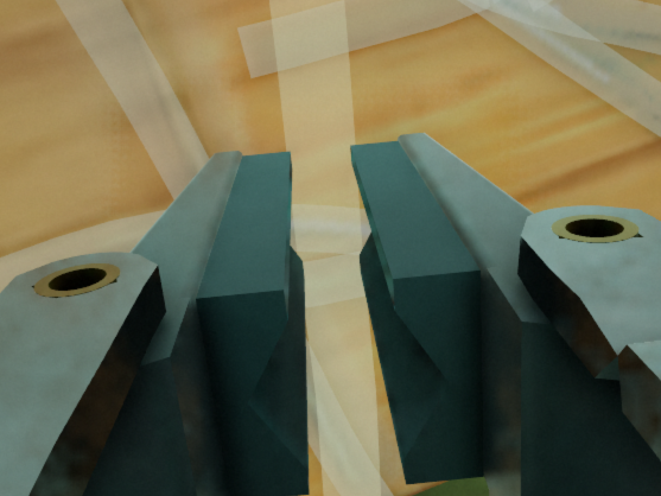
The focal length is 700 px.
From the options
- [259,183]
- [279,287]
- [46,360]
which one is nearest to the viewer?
[46,360]

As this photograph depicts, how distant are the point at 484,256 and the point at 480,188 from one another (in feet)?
0.07

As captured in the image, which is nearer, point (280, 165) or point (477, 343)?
point (477, 343)

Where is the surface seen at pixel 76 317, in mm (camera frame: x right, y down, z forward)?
(-16, 4, 45)

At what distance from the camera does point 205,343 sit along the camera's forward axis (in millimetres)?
61

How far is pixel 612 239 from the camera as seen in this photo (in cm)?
4.9

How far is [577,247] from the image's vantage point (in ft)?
0.16

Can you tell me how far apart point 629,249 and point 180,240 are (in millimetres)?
43

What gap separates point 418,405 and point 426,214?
20 millimetres

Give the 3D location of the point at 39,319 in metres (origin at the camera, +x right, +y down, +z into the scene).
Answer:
(-0.018, 0.005, 0.045)

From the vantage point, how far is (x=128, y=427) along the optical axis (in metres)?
0.05

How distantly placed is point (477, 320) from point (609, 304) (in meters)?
0.02

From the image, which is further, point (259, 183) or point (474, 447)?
point (259, 183)

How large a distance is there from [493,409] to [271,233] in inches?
1.13

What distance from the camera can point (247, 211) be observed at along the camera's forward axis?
82 millimetres

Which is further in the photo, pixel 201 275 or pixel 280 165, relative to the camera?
pixel 280 165

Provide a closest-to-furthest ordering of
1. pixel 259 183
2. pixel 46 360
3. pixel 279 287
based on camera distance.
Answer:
pixel 46 360 < pixel 279 287 < pixel 259 183

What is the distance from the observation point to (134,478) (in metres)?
0.05

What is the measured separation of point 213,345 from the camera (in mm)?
61

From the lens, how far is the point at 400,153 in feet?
0.33

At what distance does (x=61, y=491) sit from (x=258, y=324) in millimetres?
30

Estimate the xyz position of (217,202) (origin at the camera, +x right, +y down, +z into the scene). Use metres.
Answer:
(-0.013, -0.005, 0.084)

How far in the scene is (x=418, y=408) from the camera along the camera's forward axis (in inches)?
2.67
